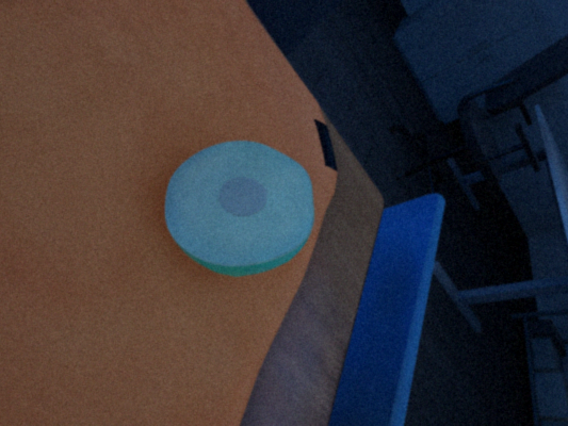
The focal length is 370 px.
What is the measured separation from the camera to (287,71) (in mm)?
245

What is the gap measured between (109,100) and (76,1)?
43 millimetres

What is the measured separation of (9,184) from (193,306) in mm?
74

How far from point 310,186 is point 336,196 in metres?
0.108

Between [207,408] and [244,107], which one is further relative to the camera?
[244,107]

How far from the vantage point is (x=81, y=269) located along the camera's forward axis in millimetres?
120

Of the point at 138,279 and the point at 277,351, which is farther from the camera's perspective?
the point at 277,351

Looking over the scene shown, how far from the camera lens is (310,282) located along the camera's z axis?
0.204m

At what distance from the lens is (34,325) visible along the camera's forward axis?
0.351 feet

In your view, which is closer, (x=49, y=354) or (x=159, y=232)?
(x=49, y=354)

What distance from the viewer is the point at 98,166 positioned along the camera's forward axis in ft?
0.441

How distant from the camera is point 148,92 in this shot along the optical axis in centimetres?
16.0

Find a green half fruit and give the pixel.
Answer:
(239,233)

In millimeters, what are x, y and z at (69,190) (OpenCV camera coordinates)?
(-73, -8, 125)

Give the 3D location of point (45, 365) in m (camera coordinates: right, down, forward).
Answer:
(-0.069, 0.044, 0.106)

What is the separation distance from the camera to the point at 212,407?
0.138 meters

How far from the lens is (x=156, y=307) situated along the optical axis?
13.5 cm

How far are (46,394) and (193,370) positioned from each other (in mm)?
48
